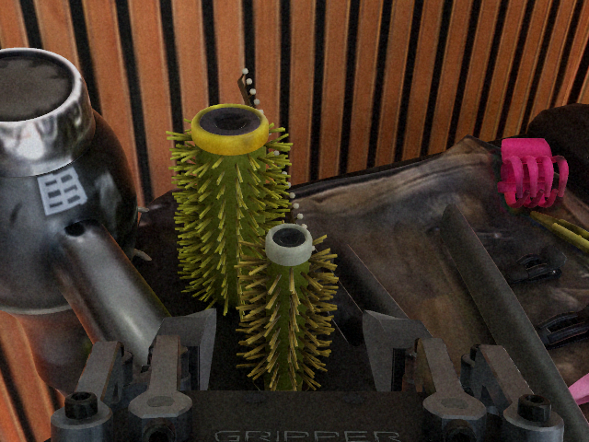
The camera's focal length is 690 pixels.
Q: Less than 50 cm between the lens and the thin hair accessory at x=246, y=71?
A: Yes
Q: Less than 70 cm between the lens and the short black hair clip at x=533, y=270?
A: Yes
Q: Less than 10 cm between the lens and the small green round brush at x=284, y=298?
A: No
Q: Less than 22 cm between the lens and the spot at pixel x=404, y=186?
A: No
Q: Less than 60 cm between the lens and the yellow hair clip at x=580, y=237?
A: Yes
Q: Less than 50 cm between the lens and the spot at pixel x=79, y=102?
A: Yes
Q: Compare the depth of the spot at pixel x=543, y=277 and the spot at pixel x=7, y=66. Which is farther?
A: The spot at pixel x=543, y=277
